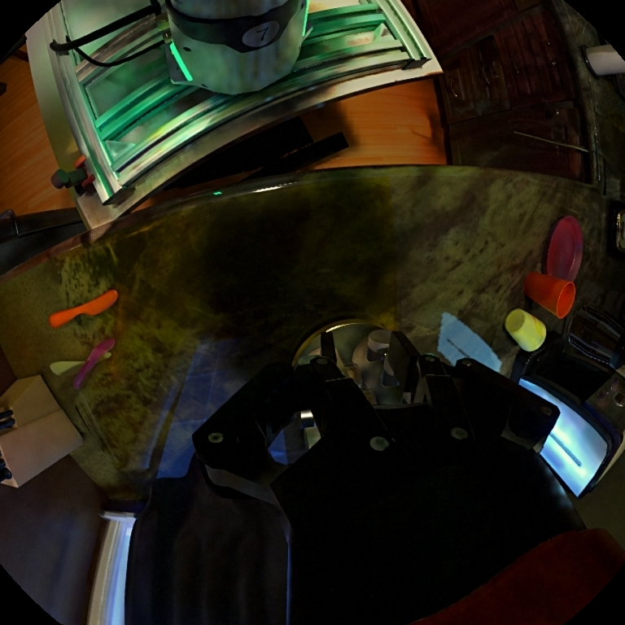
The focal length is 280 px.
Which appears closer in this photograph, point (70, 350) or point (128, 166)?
point (128, 166)

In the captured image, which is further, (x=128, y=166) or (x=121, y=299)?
(x=121, y=299)

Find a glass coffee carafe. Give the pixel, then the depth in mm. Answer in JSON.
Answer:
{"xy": [609, 330], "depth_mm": 429}

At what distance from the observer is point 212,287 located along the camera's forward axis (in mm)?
365

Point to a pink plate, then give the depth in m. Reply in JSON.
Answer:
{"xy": [560, 236], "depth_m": 0.437}

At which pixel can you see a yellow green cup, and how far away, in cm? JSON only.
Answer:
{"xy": [527, 337], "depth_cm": 44.4}

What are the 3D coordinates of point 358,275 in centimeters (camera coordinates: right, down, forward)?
(6.7, -5.4, 39.6)

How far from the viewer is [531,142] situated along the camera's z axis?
619 mm

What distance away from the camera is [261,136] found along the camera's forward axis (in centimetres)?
57.1

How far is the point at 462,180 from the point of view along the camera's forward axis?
362 mm

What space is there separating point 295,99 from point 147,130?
0.207 metres

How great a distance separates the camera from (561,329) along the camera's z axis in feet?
1.840

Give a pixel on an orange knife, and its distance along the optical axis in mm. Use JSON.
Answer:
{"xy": [112, 295], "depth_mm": 333}

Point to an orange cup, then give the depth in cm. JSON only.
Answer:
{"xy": [563, 295], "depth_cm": 40.7}

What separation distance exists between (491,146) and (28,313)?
59.43 inches

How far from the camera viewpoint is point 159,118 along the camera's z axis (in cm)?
26.9

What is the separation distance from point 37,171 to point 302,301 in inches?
66.84

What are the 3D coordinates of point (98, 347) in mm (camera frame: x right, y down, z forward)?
(-352, 58, 356)

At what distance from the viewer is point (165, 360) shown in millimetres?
393

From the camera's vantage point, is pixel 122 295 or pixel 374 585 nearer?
pixel 374 585

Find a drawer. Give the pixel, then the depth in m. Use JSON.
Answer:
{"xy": [458, 83], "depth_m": 0.817}

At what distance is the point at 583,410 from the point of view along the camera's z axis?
332 mm
